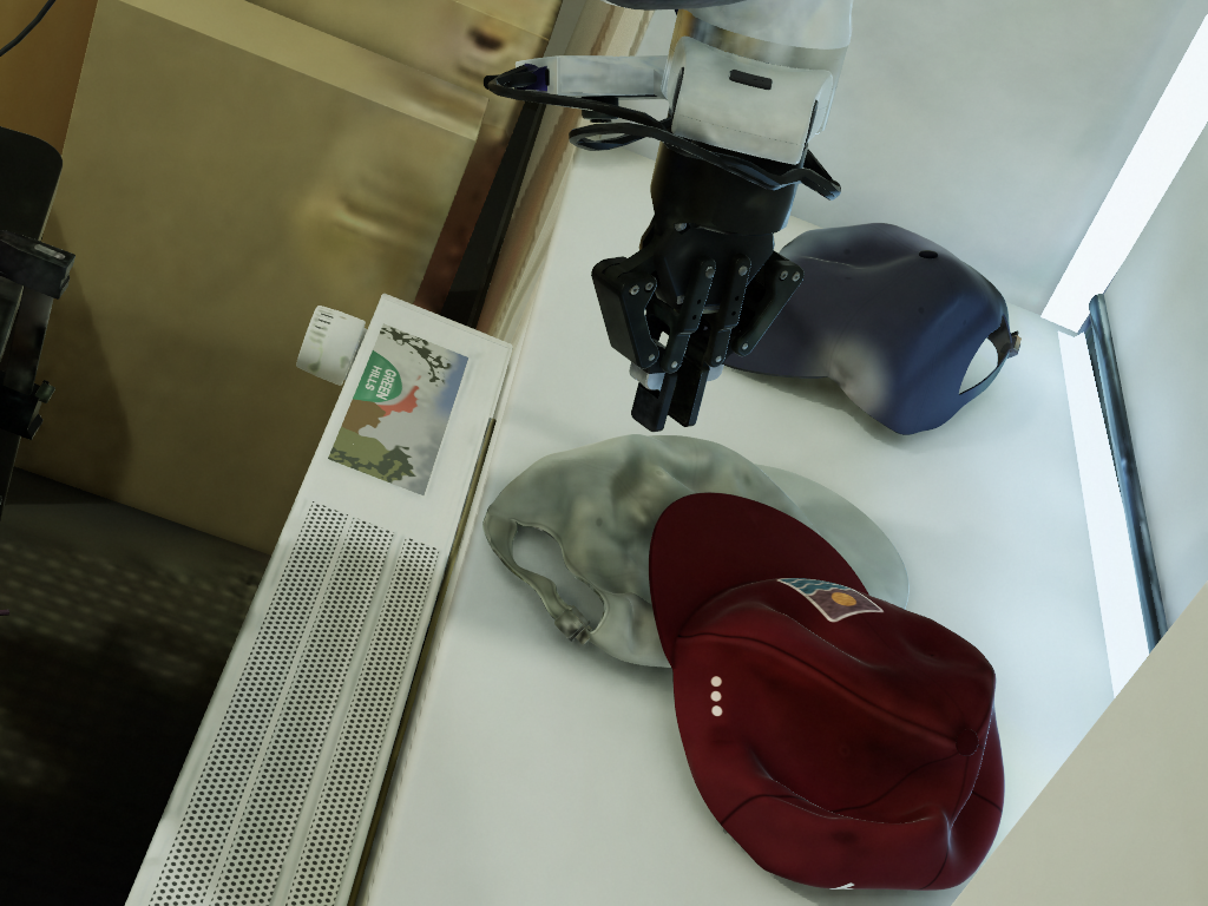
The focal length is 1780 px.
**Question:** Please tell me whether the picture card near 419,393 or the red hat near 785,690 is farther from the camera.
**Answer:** The picture card.

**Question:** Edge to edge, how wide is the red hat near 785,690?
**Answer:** Approximately 17.8 cm.

